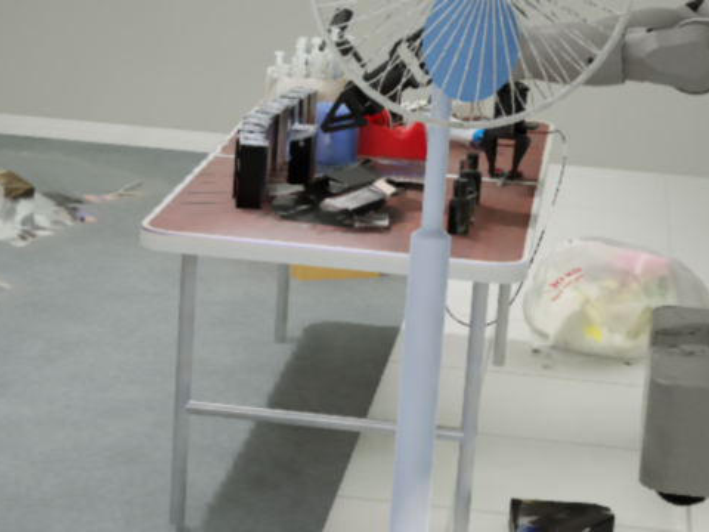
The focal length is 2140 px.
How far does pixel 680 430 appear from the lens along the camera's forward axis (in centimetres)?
352.5

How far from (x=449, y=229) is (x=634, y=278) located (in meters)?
1.24

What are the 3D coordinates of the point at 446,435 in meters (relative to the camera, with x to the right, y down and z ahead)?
(0.144, 0.264, 3.337)

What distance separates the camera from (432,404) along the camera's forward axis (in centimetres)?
285.9

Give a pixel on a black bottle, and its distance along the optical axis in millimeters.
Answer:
[461, 215], 3333 millimeters

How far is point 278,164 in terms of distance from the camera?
3.73 metres

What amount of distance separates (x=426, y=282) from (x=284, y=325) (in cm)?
163.4

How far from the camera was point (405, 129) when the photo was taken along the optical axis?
3892mm

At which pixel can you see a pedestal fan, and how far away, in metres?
(458, 56), 2.654 metres

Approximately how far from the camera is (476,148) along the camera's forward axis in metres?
4.00

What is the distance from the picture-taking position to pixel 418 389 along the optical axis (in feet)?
9.34

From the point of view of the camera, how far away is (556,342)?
14.895 feet

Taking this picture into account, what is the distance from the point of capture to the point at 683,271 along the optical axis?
14.987 ft

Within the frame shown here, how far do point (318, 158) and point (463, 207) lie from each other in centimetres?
52.2

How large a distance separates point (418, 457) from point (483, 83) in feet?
1.75

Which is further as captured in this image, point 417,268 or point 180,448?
point 180,448

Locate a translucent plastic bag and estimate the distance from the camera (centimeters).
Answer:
[573,300], 450.7 centimeters

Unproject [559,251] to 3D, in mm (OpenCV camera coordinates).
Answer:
(454, -31, 4742)

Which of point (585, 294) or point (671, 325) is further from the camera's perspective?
point (585, 294)

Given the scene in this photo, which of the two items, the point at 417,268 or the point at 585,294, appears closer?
the point at 417,268
